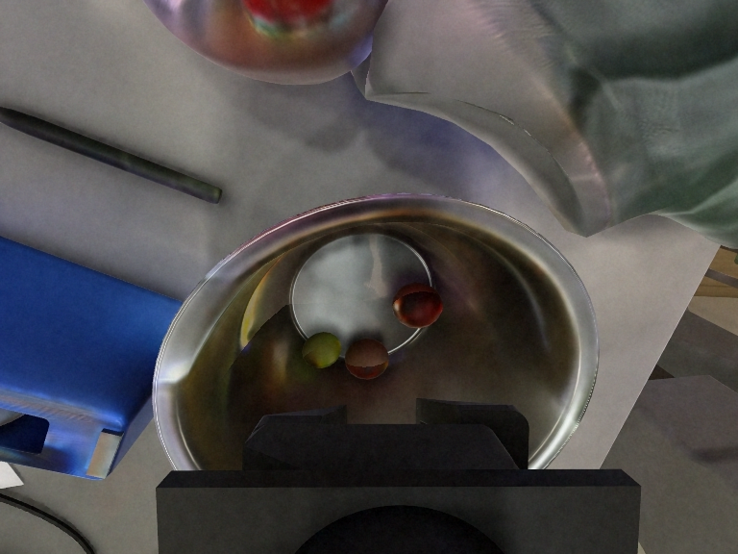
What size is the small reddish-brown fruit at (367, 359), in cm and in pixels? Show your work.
Real span ≈ 2.9 cm
Endpoints: (345, 359), (389, 359)
Apparent span = 389 − 345 = 44 px
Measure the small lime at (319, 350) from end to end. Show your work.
Real span ≈ 2.5 cm
Endpoints: (305, 360), (338, 339)
Apparent span = √((338 − 305)² + (360 − 339)²) = 39 px
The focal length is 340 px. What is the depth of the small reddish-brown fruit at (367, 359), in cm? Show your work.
Depth = focal length × real span ÷ apparent span = 340 × 2.9 ÷ 44 = 22.4 cm
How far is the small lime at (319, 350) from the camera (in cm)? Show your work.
Depth = focal length × real span ÷ apparent span = 340 × 2.5 ÷ 39 = 21.8 cm
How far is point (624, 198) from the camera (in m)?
0.124
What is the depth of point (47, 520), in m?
0.273
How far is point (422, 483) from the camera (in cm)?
7.4
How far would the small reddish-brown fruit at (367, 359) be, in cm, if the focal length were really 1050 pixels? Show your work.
Depth = focal length × real span ÷ apparent span = 1050 × 2.9 ÷ 44 = 69.2 cm
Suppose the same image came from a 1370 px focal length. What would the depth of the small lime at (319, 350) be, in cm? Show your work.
Depth = focal length × real span ÷ apparent span = 1370 × 2.5 ÷ 39 = 87.8 cm
